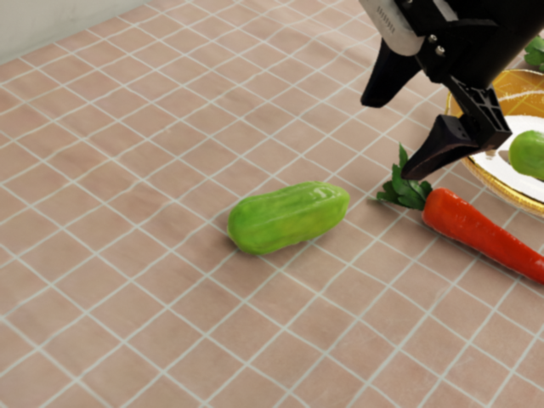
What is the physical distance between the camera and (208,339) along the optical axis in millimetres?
613

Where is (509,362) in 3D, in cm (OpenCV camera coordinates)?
(18.8, 12.5, 64.2)

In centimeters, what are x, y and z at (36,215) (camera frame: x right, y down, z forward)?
(-19.7, 1.0, 68.0)

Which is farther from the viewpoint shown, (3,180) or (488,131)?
(3,180)

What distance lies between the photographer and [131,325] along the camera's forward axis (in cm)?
61.2

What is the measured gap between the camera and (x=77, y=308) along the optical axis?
615mm

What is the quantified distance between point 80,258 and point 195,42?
0.364m

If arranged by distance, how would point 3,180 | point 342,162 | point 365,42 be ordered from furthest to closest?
point 365,42, point 342,162, point 3,180

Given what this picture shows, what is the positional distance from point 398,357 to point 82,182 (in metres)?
0.313

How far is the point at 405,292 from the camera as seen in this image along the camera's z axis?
674mm

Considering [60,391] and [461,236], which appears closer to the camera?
[60,391]

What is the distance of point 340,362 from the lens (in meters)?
0.612

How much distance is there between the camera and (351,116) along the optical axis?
864 millimetres

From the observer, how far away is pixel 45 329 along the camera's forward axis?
595mm

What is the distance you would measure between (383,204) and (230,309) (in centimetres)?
20.4

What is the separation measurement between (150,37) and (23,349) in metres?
0.451

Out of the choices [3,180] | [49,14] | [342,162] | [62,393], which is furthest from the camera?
[49,14]

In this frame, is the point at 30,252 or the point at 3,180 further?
the point at 3,180

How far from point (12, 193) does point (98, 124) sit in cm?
12.5

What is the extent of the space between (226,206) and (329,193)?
0.308 feet

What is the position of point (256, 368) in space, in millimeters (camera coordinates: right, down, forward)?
(-12, 121, 598)

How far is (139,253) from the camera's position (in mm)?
667

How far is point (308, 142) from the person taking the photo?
81.9 cm
